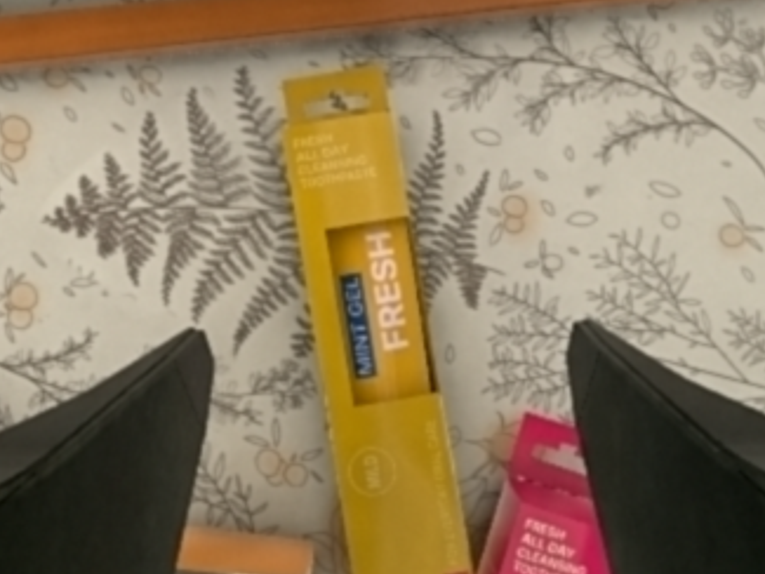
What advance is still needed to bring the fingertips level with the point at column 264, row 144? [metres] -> 0.140
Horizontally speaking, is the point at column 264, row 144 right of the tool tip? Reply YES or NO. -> NO
